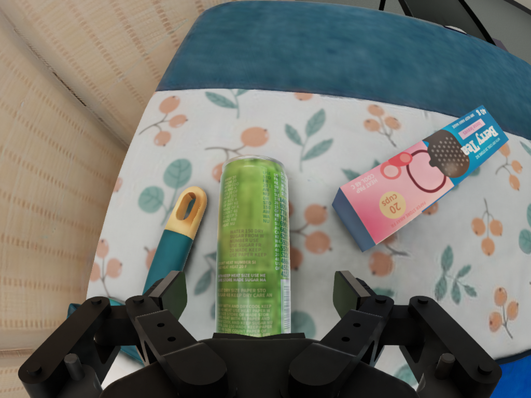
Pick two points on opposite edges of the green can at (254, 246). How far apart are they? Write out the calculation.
True size ≈ 5.4 cm
Edge pixels: (216, 246), (289, 246)
Size in pixels = 289 - 216 = 73 px
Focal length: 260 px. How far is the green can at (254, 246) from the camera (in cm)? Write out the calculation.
Depth = focal length * true size / size in pixels = 260 * 5.4 / 73 = 19.2 cm
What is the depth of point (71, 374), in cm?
4.9
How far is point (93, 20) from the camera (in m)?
0.304
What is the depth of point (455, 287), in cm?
19.3
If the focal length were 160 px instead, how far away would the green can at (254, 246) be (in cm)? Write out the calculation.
Depth = focal length * true size / size in pixels = 160 * 5.4 / 73 = 11.8 cm
